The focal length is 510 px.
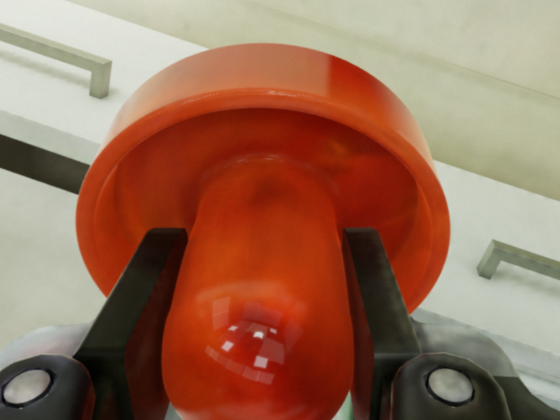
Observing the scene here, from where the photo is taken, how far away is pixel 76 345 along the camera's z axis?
0.070 meters

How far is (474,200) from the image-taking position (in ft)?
1.824

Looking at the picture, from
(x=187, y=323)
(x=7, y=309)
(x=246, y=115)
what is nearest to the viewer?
(x=187, y=323)

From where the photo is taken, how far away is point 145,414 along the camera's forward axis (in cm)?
7.3

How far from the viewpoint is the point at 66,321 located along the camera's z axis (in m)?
0.265

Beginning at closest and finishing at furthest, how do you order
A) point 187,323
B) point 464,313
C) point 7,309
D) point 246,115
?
point 187,323 < point 246,115 < point 7,309 < point 464,313

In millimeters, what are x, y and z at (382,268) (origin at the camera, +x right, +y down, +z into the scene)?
(16, 9, 81)

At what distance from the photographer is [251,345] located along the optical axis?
0.072 meters

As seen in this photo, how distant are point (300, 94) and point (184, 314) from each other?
38 millimetres

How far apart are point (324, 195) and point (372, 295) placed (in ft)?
0.115

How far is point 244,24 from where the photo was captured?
0.709 metres

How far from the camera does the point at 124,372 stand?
65 millimetres

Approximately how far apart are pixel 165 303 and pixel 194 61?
43 mm

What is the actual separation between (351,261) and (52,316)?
8.87 inches

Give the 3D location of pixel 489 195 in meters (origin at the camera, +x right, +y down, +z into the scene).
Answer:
(0.241, -0.017, 0.584)

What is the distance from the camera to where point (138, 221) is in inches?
4.60

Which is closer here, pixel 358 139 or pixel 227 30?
pixel 358 139

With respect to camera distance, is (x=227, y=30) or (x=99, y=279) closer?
(x=99, y=279)

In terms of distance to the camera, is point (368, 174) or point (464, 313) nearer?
point (368, 174)

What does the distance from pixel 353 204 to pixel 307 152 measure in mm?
17

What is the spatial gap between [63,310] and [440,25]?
1.917ft

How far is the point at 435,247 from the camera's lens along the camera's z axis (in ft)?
0.333

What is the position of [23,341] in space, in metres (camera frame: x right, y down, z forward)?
(-0.035, 0.018, 0.071)
